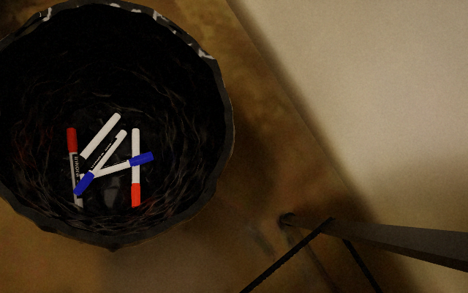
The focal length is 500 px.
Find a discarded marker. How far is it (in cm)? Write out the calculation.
Position in the image: (119, 138)
Endpoints: (75, 194), (125, 131)
Size in the image = sqrt((125 - 75)^2 + (194 - 131)^2) = 80 px
Actual size ≈ 13.8 cm
Distance = focal length * actual size / size in the image = 500 * 13.8 / 80 = 86.2 cm
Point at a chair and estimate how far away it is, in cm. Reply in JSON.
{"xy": [428, 248], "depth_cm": 45.9}
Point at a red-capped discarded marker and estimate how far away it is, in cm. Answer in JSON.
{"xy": [75, 176], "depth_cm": 81.6}
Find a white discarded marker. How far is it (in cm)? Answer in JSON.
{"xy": [103, 135], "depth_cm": 85.6}
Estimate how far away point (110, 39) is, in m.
0.69
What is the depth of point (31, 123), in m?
0.71
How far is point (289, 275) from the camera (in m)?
0.92
